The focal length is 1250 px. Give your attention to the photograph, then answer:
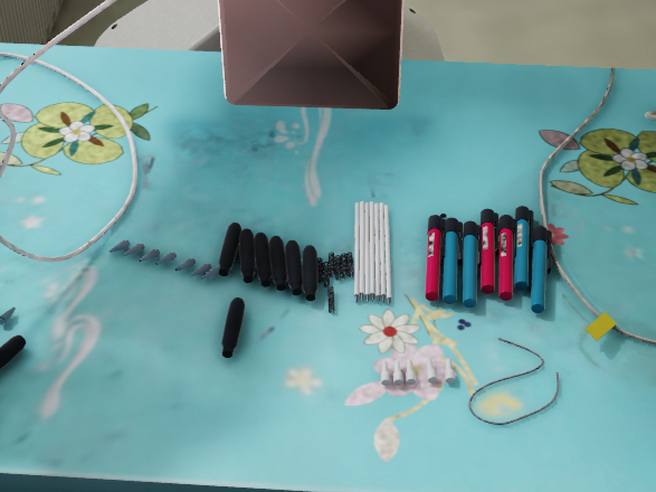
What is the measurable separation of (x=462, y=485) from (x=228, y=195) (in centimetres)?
31.9

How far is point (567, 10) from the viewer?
2.481 meters

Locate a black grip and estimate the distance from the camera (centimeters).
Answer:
(233, 322), 86.4 centimeters

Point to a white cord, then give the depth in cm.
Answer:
(17, 69), 79.5 cm

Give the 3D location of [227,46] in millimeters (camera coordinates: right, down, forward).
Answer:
(-44, -88, 551)

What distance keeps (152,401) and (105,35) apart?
1.027m

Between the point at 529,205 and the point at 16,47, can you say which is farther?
the point at 16,47

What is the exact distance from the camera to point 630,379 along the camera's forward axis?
0.847 metres

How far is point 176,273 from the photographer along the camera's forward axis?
3.006ft

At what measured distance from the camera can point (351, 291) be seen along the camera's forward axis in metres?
0.905

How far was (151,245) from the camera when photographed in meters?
0.938

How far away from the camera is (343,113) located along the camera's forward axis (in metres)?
1.061

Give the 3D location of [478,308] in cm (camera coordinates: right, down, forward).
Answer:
(10.7, 4.4, 89.4)

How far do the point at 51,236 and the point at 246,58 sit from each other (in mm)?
432

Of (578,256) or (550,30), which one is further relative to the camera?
(550,30)

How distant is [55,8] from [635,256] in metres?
1.698

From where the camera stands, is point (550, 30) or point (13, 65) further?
point (550, 30)

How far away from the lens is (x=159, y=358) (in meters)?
0.855

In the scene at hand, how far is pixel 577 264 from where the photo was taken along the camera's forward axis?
0.929 meters

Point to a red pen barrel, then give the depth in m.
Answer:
(486, 236), 0.933 m
